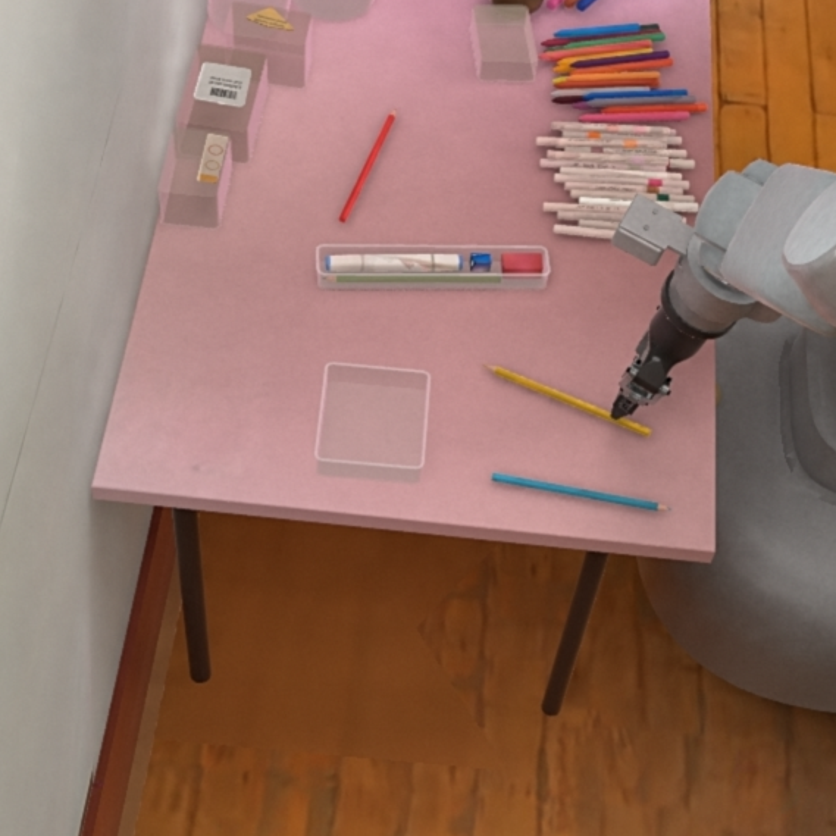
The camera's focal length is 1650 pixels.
**need width of the clear plastic box at <369, 445>
No need to be exact.**
The clear plastic box at <369, 445>: about 0.1 metres.

**What's the depth to the translucent box at <218, 100>? No need to be exact.**
1.6 metres.

**What's the camera's distance to the clear plastic box at <369, 445>? No need to be exact.**
Close to 1.5 metres.

